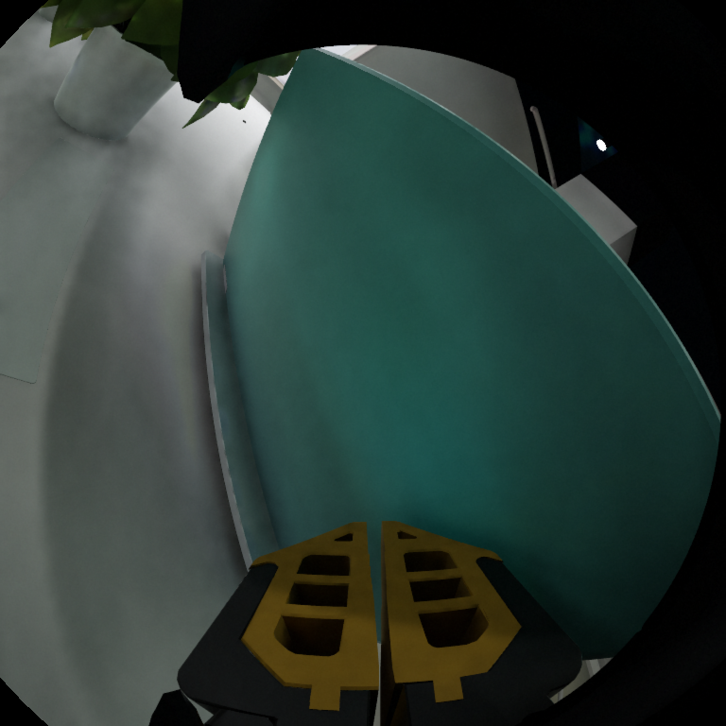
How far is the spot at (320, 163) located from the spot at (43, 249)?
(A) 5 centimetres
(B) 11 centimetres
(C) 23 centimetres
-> C
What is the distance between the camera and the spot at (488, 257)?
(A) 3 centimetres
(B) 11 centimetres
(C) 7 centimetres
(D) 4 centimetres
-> C
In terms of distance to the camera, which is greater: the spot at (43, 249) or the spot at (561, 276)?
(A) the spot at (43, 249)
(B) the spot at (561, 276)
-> A
